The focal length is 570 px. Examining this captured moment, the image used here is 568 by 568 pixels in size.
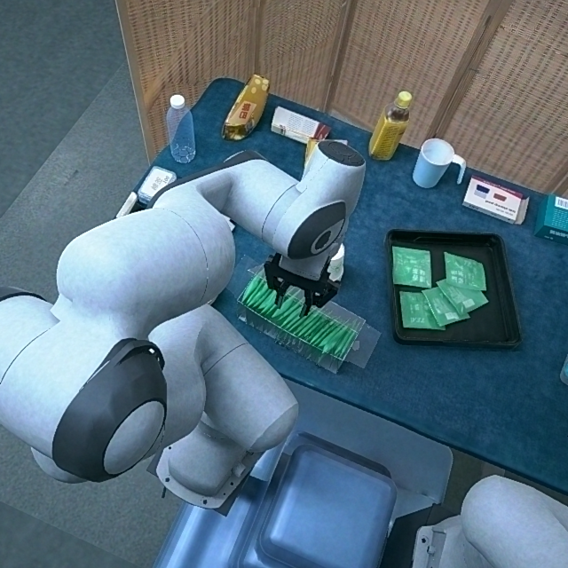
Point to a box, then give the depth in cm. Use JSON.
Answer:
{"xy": [244, 277], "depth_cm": 114.5}

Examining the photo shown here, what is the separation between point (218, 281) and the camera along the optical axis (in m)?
0.57

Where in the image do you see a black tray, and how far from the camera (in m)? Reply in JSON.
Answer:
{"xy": [498, 320], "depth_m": 1.252}

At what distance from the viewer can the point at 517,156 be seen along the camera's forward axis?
2.03 m

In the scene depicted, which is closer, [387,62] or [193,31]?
[193,31]

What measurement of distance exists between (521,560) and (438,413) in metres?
0.50

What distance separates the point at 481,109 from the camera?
194.2 centimetres

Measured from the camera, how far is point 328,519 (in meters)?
1.01

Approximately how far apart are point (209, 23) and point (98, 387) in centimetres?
127.3

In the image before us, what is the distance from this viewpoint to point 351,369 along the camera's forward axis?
1176 mm

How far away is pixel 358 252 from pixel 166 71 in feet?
2.42

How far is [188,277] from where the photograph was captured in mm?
521

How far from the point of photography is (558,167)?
6.512ft

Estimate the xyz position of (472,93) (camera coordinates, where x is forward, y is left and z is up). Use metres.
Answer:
(1.910, -0.634, 0.640)

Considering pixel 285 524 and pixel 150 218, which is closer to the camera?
pixel 150 218

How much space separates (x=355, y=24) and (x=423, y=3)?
11.48 inches

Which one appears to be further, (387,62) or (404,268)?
(387,62)

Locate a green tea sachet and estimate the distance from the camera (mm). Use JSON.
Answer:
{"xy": [466, 298], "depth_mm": 1257}

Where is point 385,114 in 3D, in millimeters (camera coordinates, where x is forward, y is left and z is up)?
(1310, -234, 390)

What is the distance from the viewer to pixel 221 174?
73.2 centimetres
